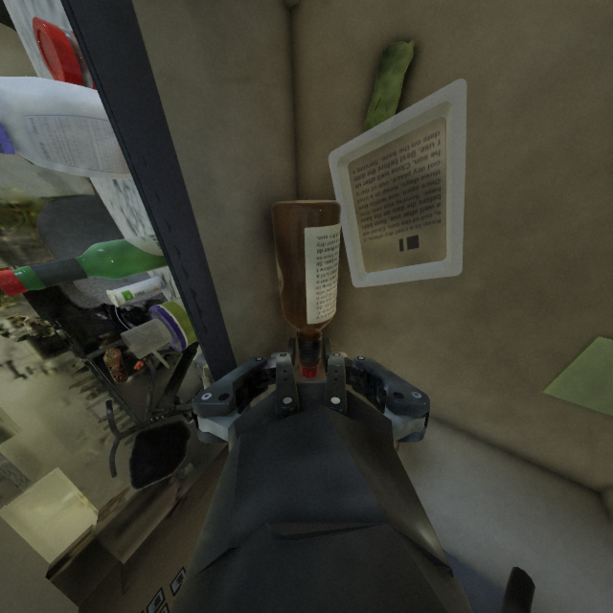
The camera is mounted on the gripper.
What's the distance to the white cylindrical container at pixel 151,285 from the camera position in cm? Tell me briefly.
Answer: 40.0 centimeters from the camera.
If you measured from the camera, would the green bottle at pixel 104,261 or the plastic tray at pixel 389,175 be closer? Answer in a sentence.
Answer: It looks like the plastic tray is nearer.
In terms of depth, which comes first from the camera: the spot at 82,124 or the green strip at pixel 394,53? Answer in a sentence.
Answer: The green strip at pixel 394,53 sits closer.
Which one is closer to the lens, the spot at 278,19 or the spot at 466,6, in this image? Tell me briefly.
Answer: Should be the spot at 466,6.
In this image, which is closer: the spot at 210,102 or the spot at 262,261? Tell me briefly.
Answer: Should be the spot at 210,102.
camera to the brown sauce bottle at pixel 313,280 distance pls
Use cm. Answer in a sentence.
Answer: Its depth is about 14.6 centimeters.
I want to know how far the spot at 393,55 is from the camera. Use cm. Answer in a sentence.
Answer: It's 10.1 centimeters away.
How far does the camera sit from the spot at 90,161 in cm? Tell me briefly.
Answer: Roughly 19.5 centimeters from the viewpoint.
